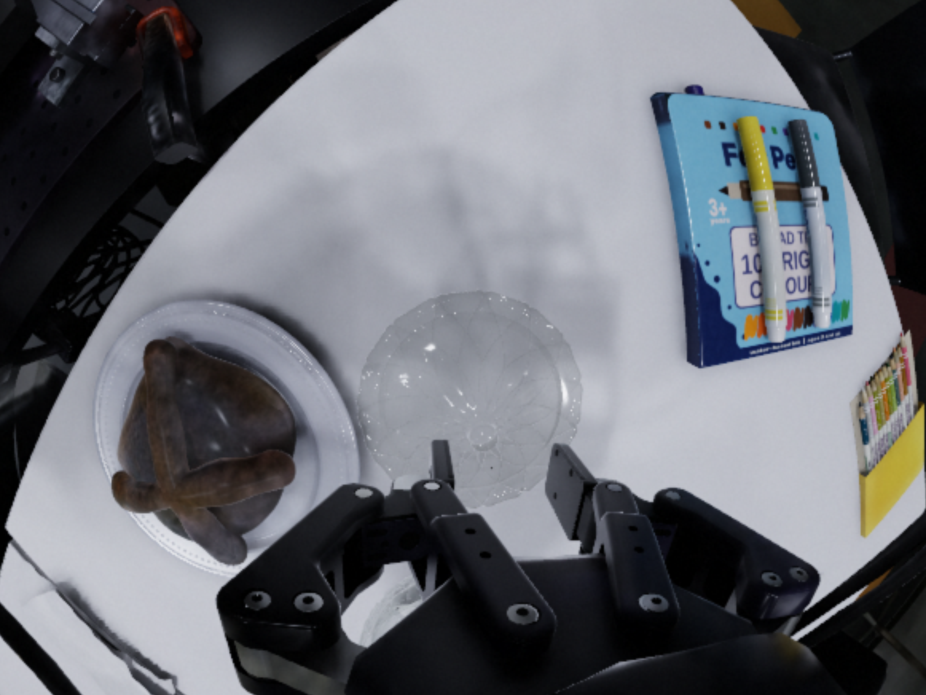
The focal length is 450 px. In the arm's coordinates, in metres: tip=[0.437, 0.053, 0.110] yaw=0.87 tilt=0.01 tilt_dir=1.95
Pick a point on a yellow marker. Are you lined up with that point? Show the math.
Yellow marker: at (773, 311)
Where the gripper would land: (487, 436)
Gap right in the picture ≈ 0.177 m
Gap up in the picture ≈ 0.073 m
Picture right, in the arm's axes = (cos(yaw), sin(yaw)) = (cos(0.87), sin(0.87)) = (0.645, 0.764)
Picture up, in the arm's axes = (-sin(yaw), cos(yaw)) = (-0.764, 0.645)
Move = gap right · picture right + gap up · picture up = 0.177 · (0.645, 0.764) + 0.073 · (-0.764, 0.645) = (0.058, 0.182) m
Goal = tip + move = (0.437, 0.053) + (0.058, 0.182) = (0.495, 0.235) m
Distance to move = √(0.058² + 0.182²) = 0.191 m
Lined up (within 0.02 m)? 0.191 ≥ 0.02, so no
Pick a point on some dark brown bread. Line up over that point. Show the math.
Dark brown bread: at (219, 434)
Where the gripper would land: (487, 436)
Gap right in the picture ≈ -0.139 m
Gap up in the picture ≈ -0.019 m
Picture right, in the arm's axes = (cos(yaw), sin(yaw)) = (cos(0.87), sin(0.87)) = (0.645, 0.764)
Picture up, in the arm's axes = (-sin(yaw), cos(yaw)) = (-0.764, 0.645)
Move = gap right · picture right + gap up · picture up = -0.139 · (0.645, 0.764) + (-0.019) · (-0.764, 0.645) = (-0.075, -0.118) m
Goal = tip + move = (0.437, 0.053) + (-0.075, -0.118) = (0.362, -0.065) m
Distance to move = √((-0.075)² + (-0.118)²) = 0.140 m
Lined up before moving (within 0.02 m)? 0.140 ≥ 0.02, so no
